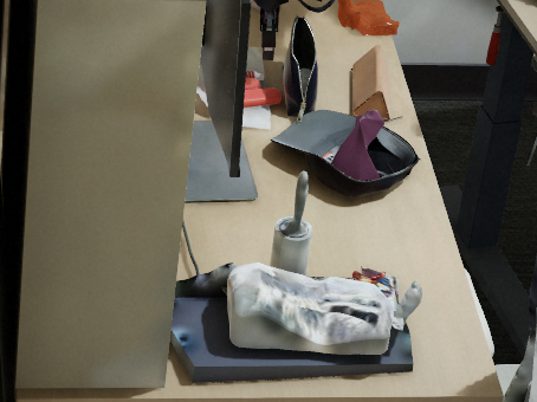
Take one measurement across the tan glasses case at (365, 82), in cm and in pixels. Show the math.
Physical size ~ 7.0 cm
Endpoints: (352, 82), (389, 82)
Apparent size = 389 - 352 = 37 px
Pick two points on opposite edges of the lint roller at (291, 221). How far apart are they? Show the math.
Physical size ~ 5.4 cm
Endpoints: (278, 219), (309, 224)
Apparent size = sqrt((309 - 278)**2 + (224 - 219)**2) = 31 px
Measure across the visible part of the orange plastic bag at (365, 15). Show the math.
Physical size ~ 12.7 cm
Endpoints: (338, 5), (397, 28)
Apparent size = sqrt((397 - 338)**2 + (28 - 5)**2) = 63 px
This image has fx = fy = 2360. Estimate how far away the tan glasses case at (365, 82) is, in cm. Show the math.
Depth = focal length * physical size / apparent size = 2360 * 7.0 / 37 = 446.5 cm
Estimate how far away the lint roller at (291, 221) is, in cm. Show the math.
Depth = focal length * physical size / apparent size = 2360 * 5.4 / 31 = 411.1 cm
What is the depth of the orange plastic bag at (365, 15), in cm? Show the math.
Depth = focal length * physical size / apparent size = 2360 * 12.7 / 63 = 475.7 cm
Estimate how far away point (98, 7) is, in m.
3.351
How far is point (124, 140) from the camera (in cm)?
349.6
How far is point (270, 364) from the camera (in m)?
3.827
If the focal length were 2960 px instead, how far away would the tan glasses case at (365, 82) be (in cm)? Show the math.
Depth = focal length * physical size / apparent size = 2960 * 7.0 / 37 = 560.0 cm
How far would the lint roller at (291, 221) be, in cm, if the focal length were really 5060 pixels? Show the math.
Depth = focal length * physical size / apparent size = 5060 * 5.4 / 31 = 881.4 cm
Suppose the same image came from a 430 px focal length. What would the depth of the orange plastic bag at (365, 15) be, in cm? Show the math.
Depth = focal length * physical size / apparent size = 430 * 12.7 / 63 = 86.7 cm
